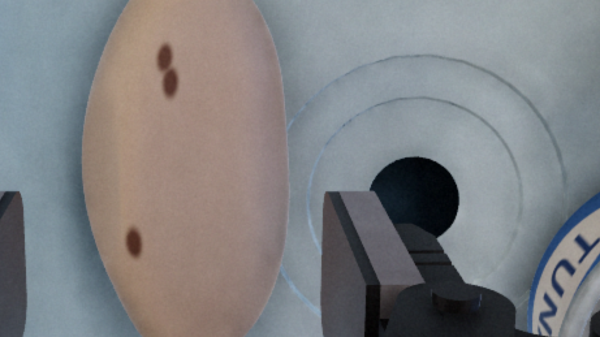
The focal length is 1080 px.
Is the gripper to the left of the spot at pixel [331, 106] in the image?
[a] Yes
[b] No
[a]
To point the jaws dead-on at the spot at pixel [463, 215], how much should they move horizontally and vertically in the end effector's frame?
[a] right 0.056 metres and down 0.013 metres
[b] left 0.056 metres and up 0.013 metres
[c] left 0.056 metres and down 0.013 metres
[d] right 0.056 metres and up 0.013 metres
[a]
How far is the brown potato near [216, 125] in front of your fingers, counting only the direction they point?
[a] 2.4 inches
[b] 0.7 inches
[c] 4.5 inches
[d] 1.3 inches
[d]
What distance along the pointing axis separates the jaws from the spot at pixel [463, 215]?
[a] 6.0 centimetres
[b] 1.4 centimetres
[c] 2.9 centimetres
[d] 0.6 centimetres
[a]
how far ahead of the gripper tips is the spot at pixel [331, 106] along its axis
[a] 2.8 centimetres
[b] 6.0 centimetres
[b]
